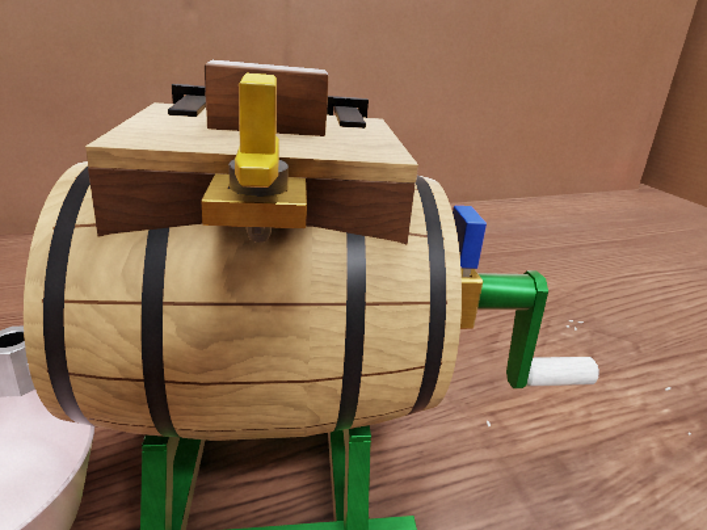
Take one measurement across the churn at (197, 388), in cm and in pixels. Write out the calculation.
Physical size ≈ 15.1 cm
Edges: (32, 382), (443, 399)
Apparent size = √((443 − 32)² + (399 − 382)²) = 411 px
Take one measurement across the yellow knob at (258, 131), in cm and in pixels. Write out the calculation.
Physical size ≈ 3.6 cm
Edges: (258, 73), (258, 196)
Apparent size = 196 − 73 = 123 px
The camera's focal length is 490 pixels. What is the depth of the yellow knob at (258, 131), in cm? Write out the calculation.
Depth = focal length × physical size / apparent size = 490 × 3.6 / 123 = 14.3 cm
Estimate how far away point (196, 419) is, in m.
0.18
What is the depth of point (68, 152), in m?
0.50
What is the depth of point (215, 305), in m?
0.17
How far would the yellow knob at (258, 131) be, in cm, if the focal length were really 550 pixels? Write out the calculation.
Depth = focal length × physical size / apparent size = 550 × 3.6 / 123 = 16.1 cm
